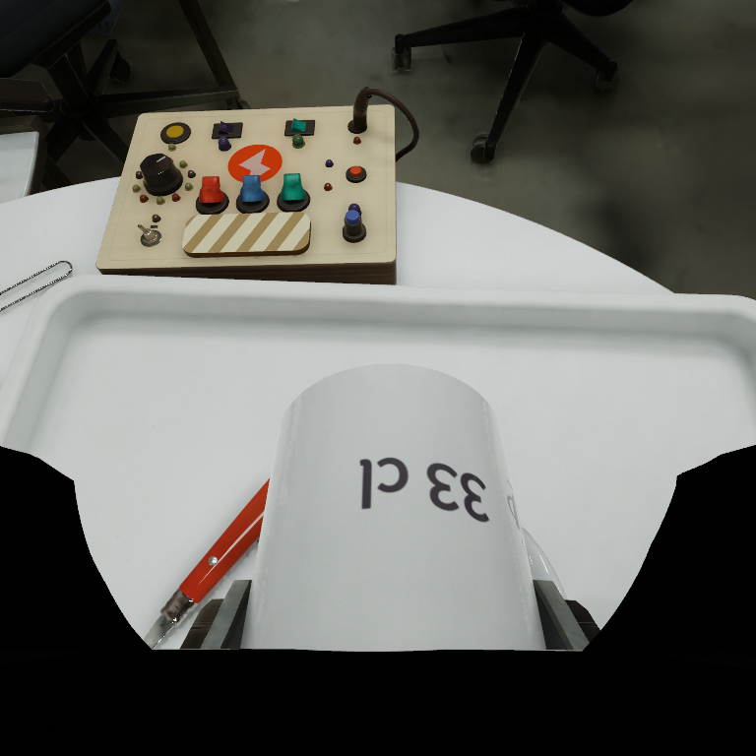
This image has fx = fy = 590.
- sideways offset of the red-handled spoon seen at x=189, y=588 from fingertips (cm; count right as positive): -9.8
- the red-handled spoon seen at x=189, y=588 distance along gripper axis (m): 0.102
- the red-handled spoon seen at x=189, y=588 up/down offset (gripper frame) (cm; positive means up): -5.8
